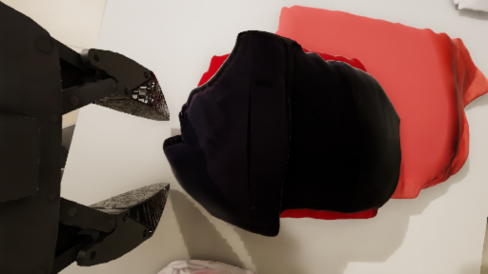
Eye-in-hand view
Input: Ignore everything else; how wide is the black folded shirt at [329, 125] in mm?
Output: 182
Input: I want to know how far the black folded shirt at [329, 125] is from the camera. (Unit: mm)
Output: 148
